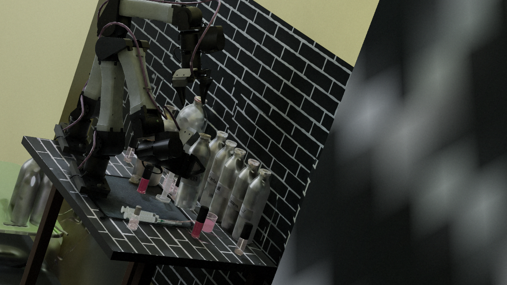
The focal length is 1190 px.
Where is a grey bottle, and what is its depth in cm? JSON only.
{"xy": [22, 197], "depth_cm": 422.0}
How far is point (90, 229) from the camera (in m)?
3.120
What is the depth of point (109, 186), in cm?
328.1
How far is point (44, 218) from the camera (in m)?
3.645
